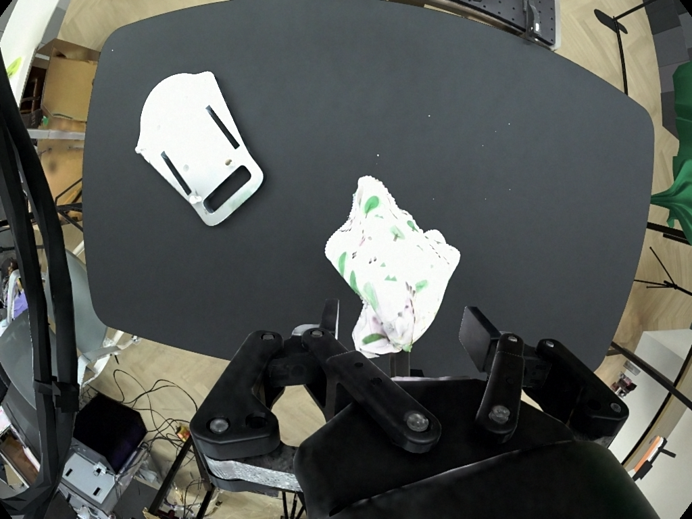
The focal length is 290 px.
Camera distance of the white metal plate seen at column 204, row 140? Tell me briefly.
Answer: 398 millimeters.
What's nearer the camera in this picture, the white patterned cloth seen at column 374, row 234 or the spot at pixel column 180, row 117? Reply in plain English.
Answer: Should be the white patterned cloth seen at column 374, row 234.
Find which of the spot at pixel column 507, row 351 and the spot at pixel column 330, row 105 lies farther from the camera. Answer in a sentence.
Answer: That would be the spot at pixel column 330, row 105.
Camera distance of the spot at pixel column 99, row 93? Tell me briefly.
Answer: Roughly 385 millimeters.
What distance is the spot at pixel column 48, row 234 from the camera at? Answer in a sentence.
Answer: I'd say 31 millimeters.
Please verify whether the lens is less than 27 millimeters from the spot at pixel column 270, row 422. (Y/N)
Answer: N.
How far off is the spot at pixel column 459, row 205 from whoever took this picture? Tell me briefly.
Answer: Maybe 438 millimeters.
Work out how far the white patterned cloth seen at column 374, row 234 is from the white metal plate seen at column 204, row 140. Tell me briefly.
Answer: Looks like 364 millimeters.
